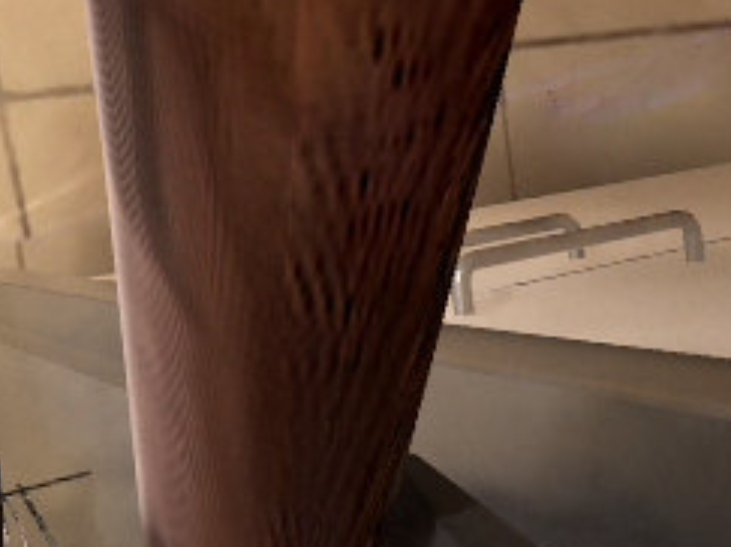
### Would the spot at pixel 329,422 be more than 100 mm from the camera in this shot? (yes/no)
no

### Is the spot at pixel 353,130 in excess of 30 mm from the lens? (yes/no)
yes

### Depth of the spot at pixel 395,31 from the viewer in mm?
52 mm or so.

### What is the distance between the camera and the spot at pixel 729,335 in mm?
Its depth is about 337 mm.

### camera to the spot at pixel 485,344 distance pls
I need it in mm.
Maybe 246 mm.

